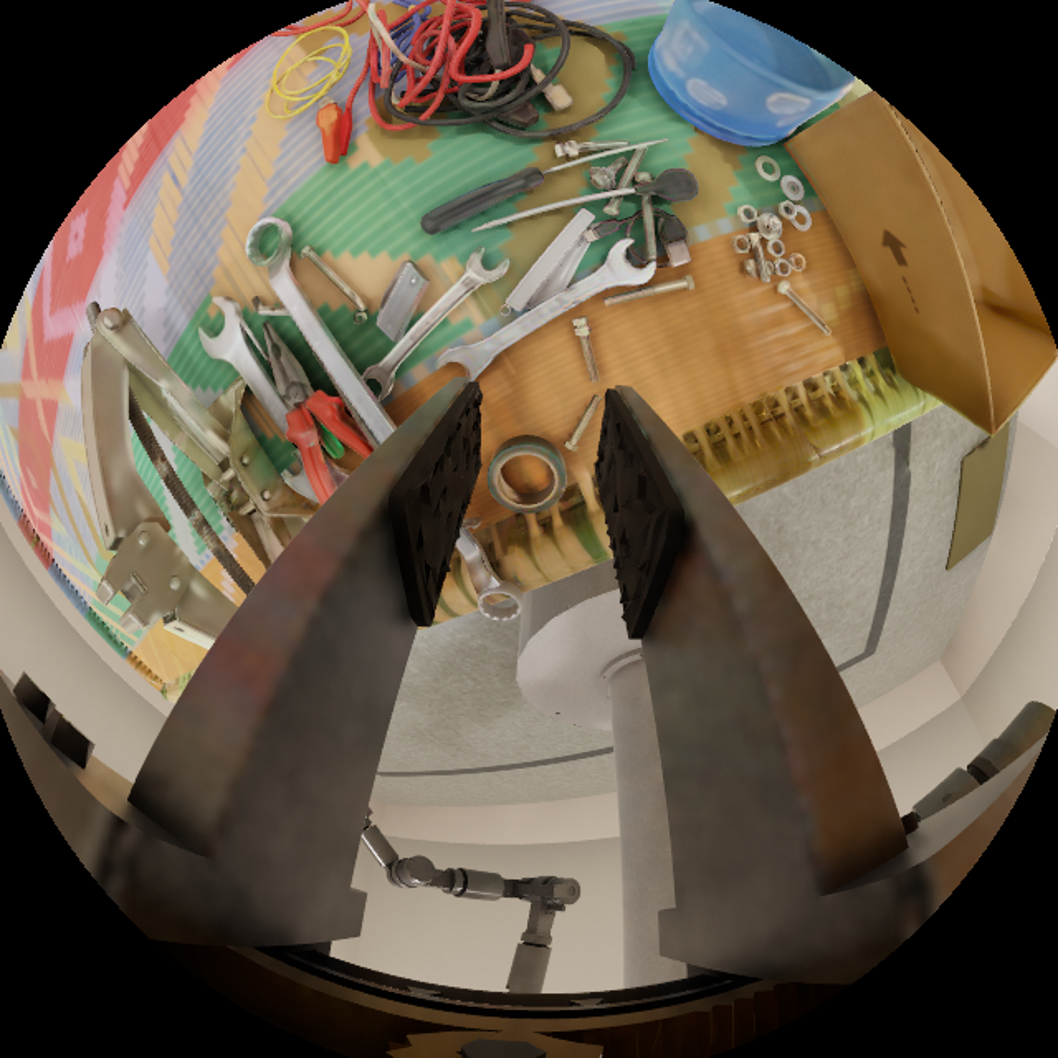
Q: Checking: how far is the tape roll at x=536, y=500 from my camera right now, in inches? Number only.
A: 10
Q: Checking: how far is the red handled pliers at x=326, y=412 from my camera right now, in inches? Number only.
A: 9
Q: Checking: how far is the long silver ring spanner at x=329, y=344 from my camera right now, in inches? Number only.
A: 7
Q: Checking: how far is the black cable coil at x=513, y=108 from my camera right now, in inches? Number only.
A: 4
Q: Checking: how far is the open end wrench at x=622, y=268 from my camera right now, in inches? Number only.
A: 7
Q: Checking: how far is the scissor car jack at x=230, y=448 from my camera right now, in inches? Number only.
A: 9
